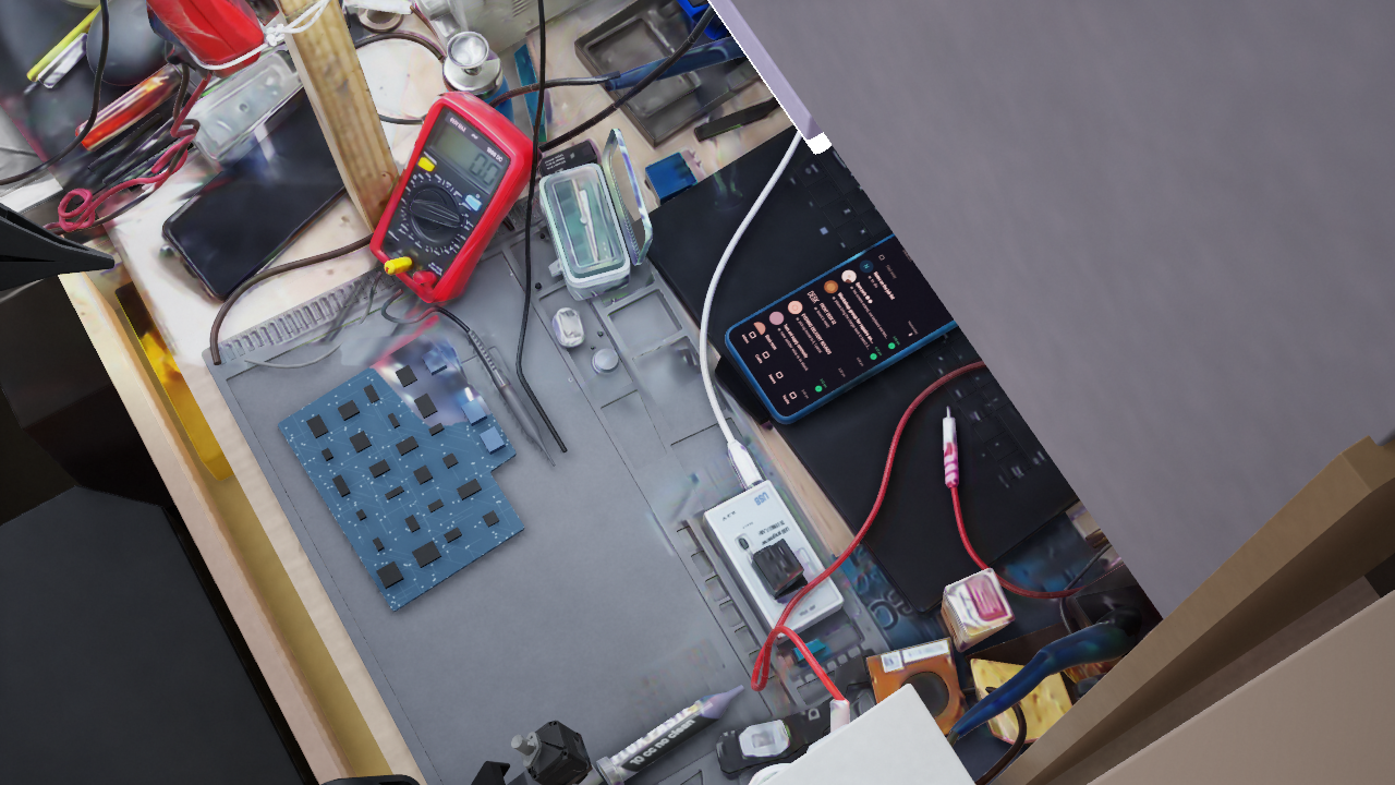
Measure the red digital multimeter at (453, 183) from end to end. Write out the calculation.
Physical size ≈ 13.1 cm
Endpoints: (397, 276), (498, 111)
Size in pixels = √((498 − 397)² + (276 − 111)²) = 193 px
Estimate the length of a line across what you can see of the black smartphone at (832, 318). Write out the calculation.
Physical size ≈ 7.9 cm
Endpoints: (810, 281), (867, 378)
Size in pixels = √((867 − 810)² + (378 − 281)²) = 113 px
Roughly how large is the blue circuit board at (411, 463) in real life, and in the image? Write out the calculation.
Physical size ≈ 15.5 cm
Endpoints: (357, 375), (473, 562)
Size in pixels = √((473 − 357)² + (562 − 375)²) = 220 px
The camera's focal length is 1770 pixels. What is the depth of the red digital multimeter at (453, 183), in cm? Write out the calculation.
Depth = focal length × physical size / size in pixels = 1770 × 13.1 / 193 = 120.1 cm
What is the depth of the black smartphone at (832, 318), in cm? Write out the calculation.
Depth = focal length × physical size / size in pixels = 1770 × 7.9 / 113 = 123.7 cm
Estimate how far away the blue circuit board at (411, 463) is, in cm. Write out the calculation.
Depth = focal length × physical size / size in pixels = 1770 × 15.5 / 220 = 124.7 cm
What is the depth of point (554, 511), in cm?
117.5
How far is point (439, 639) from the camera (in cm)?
114.5
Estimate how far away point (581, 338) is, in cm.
121.1
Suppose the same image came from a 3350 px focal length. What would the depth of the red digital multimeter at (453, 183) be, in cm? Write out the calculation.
Depth = focal length × physical size / size in pixels = 3350 × 13.1 / 193 = 227.4 cm
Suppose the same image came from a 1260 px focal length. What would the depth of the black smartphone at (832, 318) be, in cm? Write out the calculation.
Depth = focal length × physical size / size in pixels = 1260 × 7.9 / 113 = 88.1 cm
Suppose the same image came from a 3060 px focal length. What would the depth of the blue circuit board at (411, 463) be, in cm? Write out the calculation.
Depth = focal length × physical size / size in pixels = 3060 × 15.5 / 220 = 215.6 cm
